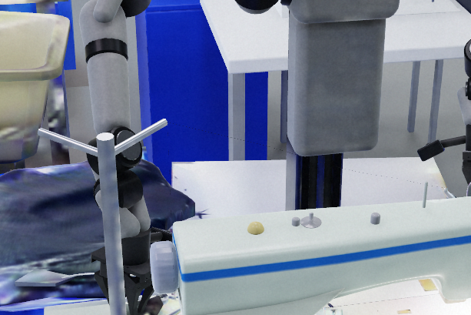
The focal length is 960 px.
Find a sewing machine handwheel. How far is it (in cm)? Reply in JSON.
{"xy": [161, 273], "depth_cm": 128.7}
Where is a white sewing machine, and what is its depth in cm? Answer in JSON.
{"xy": [320, 263], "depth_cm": 131.1}
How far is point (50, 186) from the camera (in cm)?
185.4
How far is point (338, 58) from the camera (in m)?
1.754
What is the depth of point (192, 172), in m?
2.453
